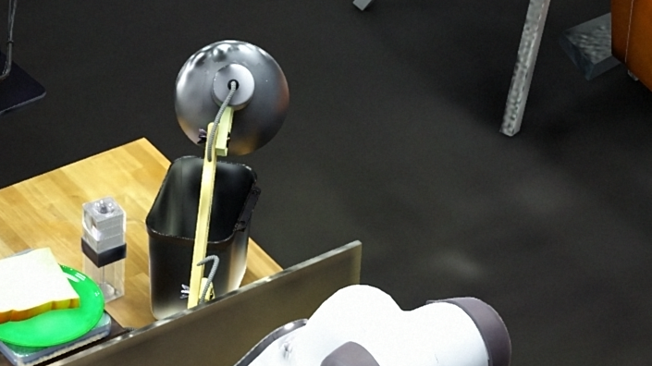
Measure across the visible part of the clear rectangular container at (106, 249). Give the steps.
Actual size ≈ 6.4 cm
Edges: (81, 249), (126, 249)
Apparent size = 126 − 81 = 45 px
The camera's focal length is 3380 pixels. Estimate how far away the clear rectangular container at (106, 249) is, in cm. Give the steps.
Distance from the camera = focal length × actual size ÷ apparent size = 3380 × 6.4 ÷ 45 = 480.7 cm
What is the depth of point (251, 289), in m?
4.333
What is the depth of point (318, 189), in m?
6.177
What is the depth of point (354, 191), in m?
6.173
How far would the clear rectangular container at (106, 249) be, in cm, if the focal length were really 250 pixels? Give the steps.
Distance from the camera = focal length × actual size ÷ apparent size = 250 × 6.4 ÷ 45 = 35.6 cm
